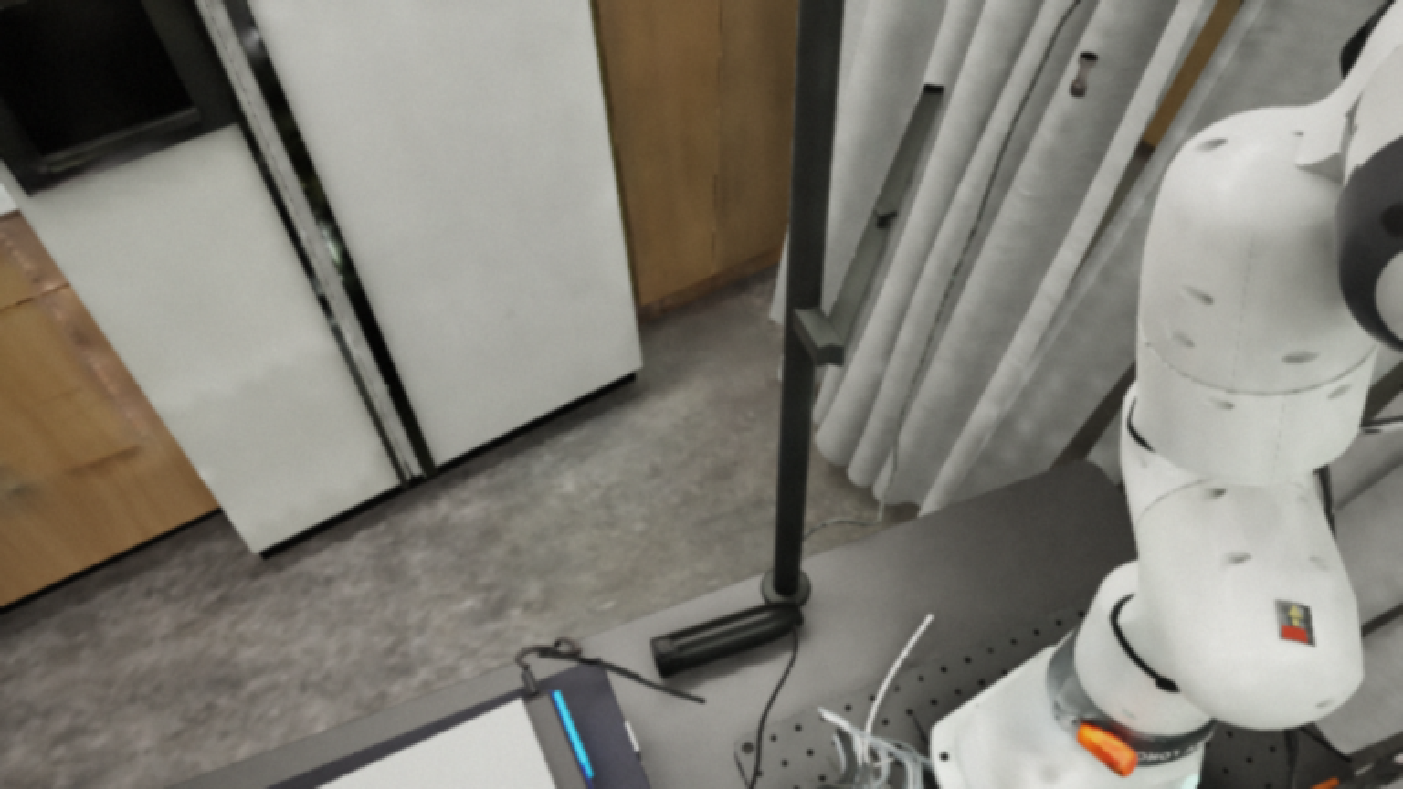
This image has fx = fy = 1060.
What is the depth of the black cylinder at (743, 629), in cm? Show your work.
Actual span ≈ 15.2 cm
Edges: (654, 660), (801, 610)
Span in pixels = sqrt((801 - 654)^2 + (660 - 610)^2) = 155 px
Distance = focal length * actual span / span in pixels = 1060 * 15.2 / 155 = 103.9 cm
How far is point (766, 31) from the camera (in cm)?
202.5
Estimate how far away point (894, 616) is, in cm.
106.3
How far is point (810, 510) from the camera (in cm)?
210.6
